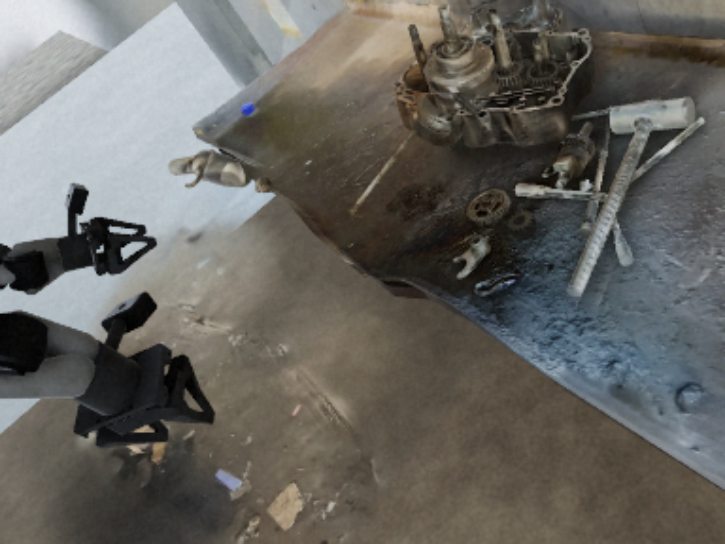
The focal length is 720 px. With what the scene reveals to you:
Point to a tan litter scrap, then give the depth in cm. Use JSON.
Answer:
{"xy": [289, 512], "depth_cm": 205.6}

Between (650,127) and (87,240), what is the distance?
876mm

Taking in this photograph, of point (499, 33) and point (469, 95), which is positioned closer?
point (499, 33)

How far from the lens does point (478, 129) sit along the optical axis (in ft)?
3.460

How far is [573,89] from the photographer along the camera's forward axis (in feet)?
3.394

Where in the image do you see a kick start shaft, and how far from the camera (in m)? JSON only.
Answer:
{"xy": [571, 153], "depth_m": 0.947}

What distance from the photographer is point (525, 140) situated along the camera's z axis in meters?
1.042

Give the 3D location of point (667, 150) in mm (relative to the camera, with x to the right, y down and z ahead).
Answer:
(393, -157, 909)

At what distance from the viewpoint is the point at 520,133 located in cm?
103.3

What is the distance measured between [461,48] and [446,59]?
30 mm

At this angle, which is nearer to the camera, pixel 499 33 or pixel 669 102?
pixel 669 102

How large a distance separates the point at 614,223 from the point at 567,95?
0.242m

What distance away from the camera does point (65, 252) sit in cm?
118.5

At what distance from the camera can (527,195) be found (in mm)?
994

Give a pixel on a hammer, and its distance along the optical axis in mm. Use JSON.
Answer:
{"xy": [646, 116], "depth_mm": 935}

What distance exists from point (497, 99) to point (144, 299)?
1.889 feet

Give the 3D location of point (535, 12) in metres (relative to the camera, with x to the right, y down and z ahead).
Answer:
(0.305, -0.458, 1.260)

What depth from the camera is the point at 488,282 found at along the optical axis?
2.984 ft

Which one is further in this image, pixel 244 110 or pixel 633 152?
pixel 244 110

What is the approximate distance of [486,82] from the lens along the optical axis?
1083mm
